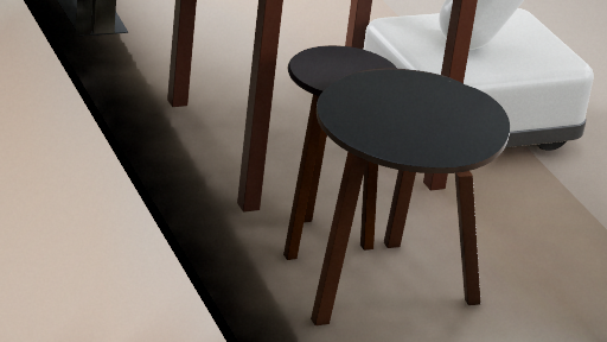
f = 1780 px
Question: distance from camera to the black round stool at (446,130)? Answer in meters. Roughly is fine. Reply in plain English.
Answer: It's about 4.2 m away.

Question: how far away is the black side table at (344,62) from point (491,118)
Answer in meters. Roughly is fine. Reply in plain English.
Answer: Roughly 0.5 m in a straight line.

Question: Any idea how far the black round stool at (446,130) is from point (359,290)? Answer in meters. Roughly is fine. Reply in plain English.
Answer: I get 0.6 m.

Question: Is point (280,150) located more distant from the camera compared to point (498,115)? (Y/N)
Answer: Y

